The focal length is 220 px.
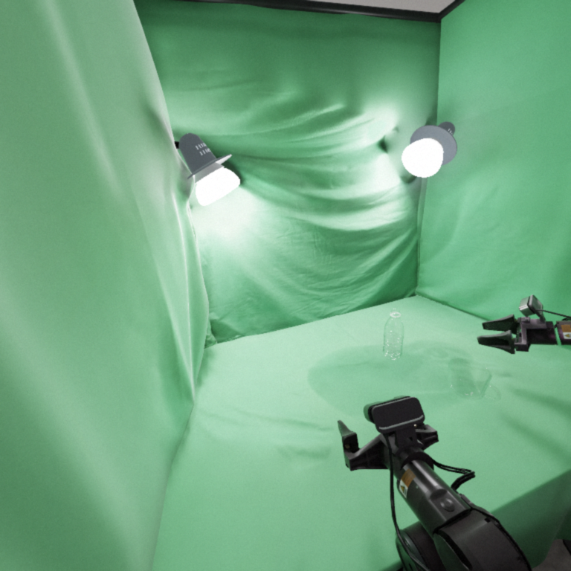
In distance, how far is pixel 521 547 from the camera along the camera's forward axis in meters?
0.474

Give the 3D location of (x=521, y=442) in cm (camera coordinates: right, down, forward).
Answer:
(51.7, 34.3, 49.1)

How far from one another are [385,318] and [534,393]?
1.614ft

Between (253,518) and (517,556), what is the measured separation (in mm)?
389

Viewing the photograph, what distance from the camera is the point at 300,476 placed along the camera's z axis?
47.2cm

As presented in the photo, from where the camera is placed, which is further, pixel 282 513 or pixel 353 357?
pixel 353 357

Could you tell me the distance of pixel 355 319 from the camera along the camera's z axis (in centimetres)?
104.3

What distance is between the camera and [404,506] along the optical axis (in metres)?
0.411

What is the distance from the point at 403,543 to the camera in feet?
0.801

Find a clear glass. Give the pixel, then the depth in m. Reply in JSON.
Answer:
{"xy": [466, 375], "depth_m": 0.643}

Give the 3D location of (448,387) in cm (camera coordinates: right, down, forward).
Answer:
(46.6, 29.2, 64.0)

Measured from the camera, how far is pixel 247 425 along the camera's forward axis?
1.949 ft

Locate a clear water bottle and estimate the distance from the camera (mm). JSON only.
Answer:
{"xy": [395, 327], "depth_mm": 721}

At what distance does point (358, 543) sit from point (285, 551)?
0.123 m

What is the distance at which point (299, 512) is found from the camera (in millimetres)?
418

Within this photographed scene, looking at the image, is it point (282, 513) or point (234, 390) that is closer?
point (282, 513)

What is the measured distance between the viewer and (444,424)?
54.4 cm

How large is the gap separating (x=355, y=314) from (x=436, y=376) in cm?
44.0

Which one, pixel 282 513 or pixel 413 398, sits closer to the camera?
pixel 413 398
